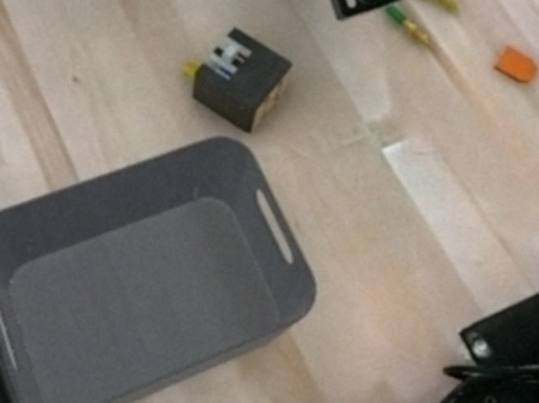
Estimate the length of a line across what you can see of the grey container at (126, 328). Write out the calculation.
True size ≈ 14.3 cm
Edges: (107, 172), (181, 382)
Apparent size = √((181 − 107)² + (382 − 172)²) = 223 px
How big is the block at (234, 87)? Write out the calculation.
True size ≈ 6.8 cm
Edges: (217, 115), (263, 45)
Apparent size = √((263 − 217)² + (115 − 45)²) = 84 px
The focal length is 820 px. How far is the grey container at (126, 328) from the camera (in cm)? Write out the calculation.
Depth = focal length × true size / apparent size = 820 × 14.3 / 223 = 52.6 cm
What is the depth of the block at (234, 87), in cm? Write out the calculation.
Depth = focal length × true size / apparent size = 820 × 6.8 / 84 = 66.4 cm
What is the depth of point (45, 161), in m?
0.639
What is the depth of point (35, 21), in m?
0.704
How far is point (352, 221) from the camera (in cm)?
63.6
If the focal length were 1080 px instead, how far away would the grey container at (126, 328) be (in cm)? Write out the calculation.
Depth = focal length × true size / apparent size = 1080 × 14.3 / 223 = 69.3 cm
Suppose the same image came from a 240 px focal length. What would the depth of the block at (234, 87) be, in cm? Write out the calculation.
Depth = focal length × true size / apparent size = 240 × 6.8 / 84 = 19.4 cm
